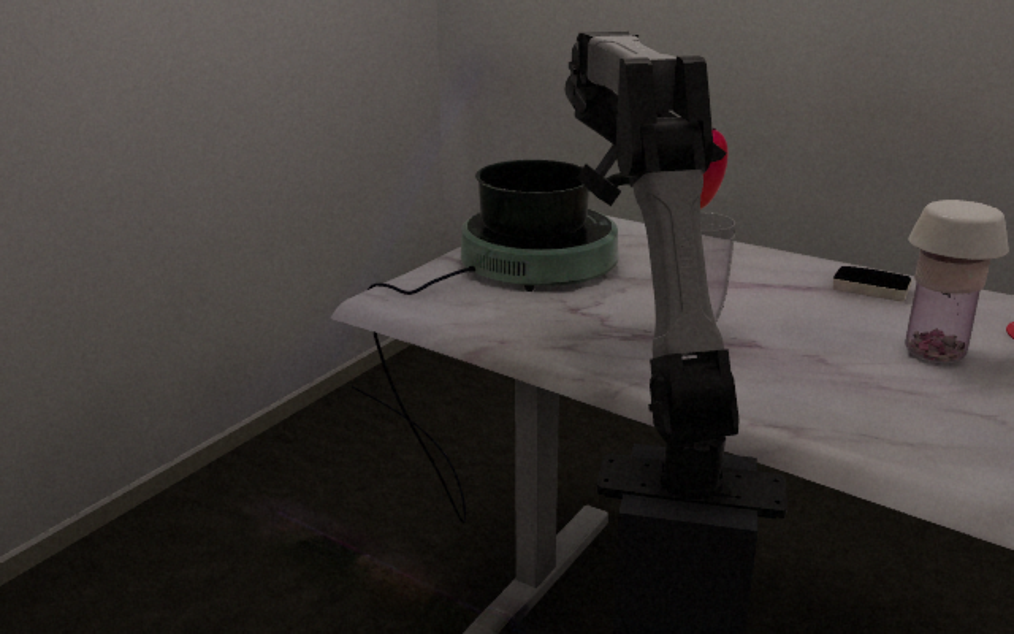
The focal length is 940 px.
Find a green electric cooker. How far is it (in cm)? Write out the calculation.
Pixel: (599, 236)
Opposite edges: (461, 253), (617, 248)
Apparent size = sqrt((617 - 461)**2 + (253 - 248)**2) = 156 px
Actual size ~ 26.5 cm
Distance = focal length * actual size / apparent size = 940 * 26.5 / 156 = 159.7 cm
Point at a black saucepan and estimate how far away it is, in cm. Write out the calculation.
Pixel: (515, 187)
Opposite edges: (480, 199), (587, 199)
Apparent size = 587 - 480 = 107 px
Actual size ~ 17.9 cm
Distance = focal length * actual size / apparent size = 940 * 17.9 / 107 = 157.3 cm
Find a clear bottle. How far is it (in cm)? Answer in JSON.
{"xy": [943, 332], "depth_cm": 125.2}
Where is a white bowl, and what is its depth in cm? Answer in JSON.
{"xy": [949, 221], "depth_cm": 119.4}
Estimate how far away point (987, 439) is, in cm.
109.5
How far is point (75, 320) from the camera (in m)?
1.97
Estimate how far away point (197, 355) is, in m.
2.27
